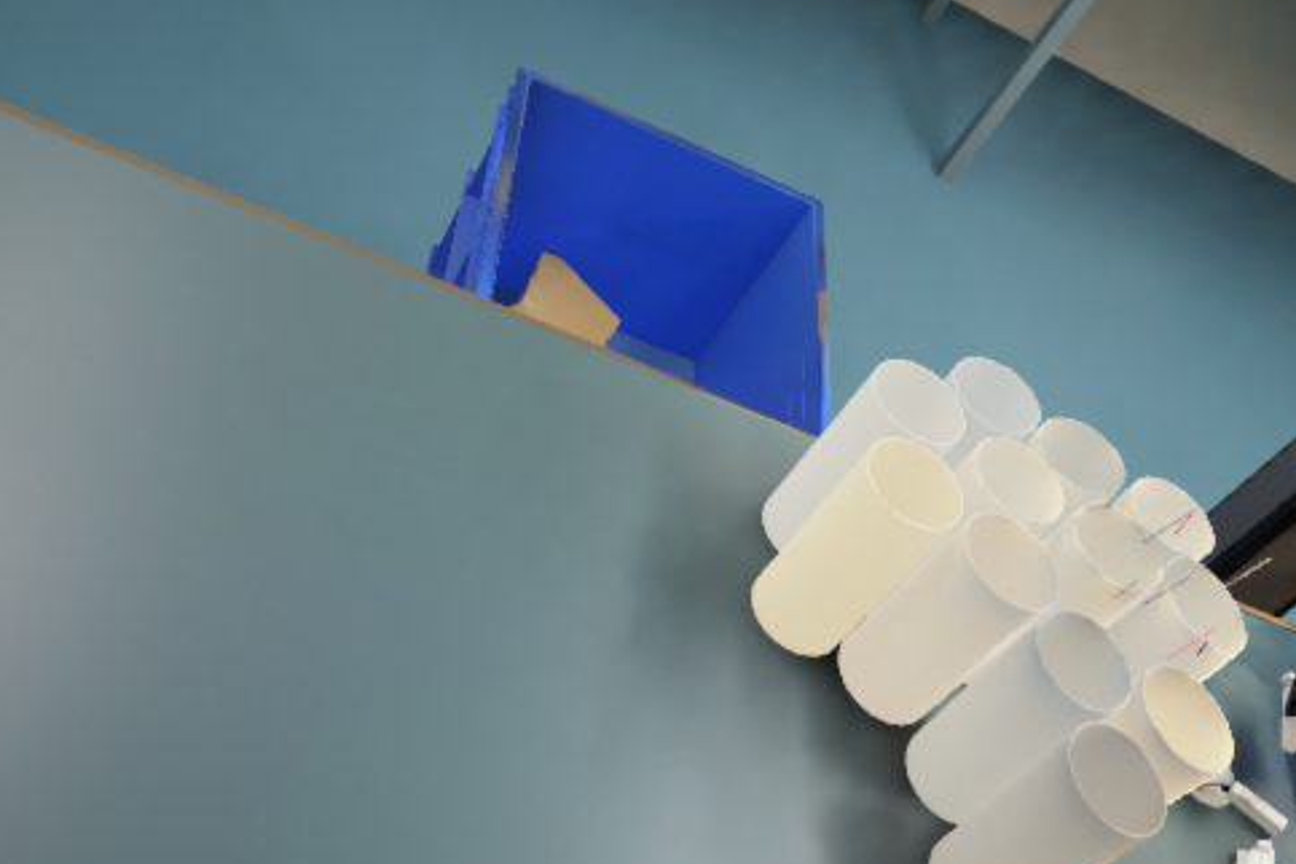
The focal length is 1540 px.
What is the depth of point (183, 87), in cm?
232.9
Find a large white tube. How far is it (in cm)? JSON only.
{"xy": [983, 588], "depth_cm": 112.3}
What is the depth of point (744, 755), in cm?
115.0
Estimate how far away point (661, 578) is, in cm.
120.7
